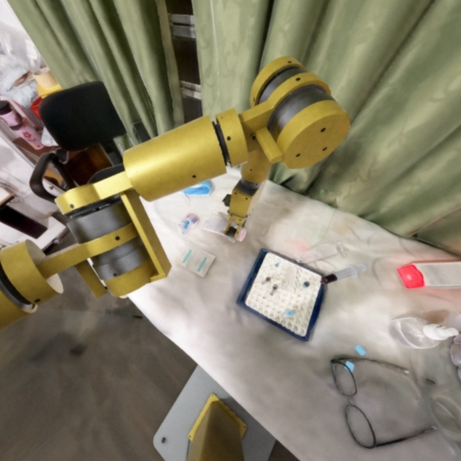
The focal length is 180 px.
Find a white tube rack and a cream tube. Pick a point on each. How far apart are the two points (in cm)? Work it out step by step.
White tube rack: pixel (265, 307), depth ≈ 47.4 cm
Cream tube: pixel (220, 221), depth ≈ 58.0 cm
Gap across the image ≈ 25.4 cm
Depth gap = 58.0 - 47.4 = 10.6 cm
Straight-line distance = √(gap across the image² + depth gap²) = √(25.4² + 10.6²) = 27.5 cm
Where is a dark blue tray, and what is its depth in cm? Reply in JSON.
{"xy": [312, 321], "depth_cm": 45.4}
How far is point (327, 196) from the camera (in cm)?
62.5
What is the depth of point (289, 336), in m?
0.456
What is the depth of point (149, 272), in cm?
25.3
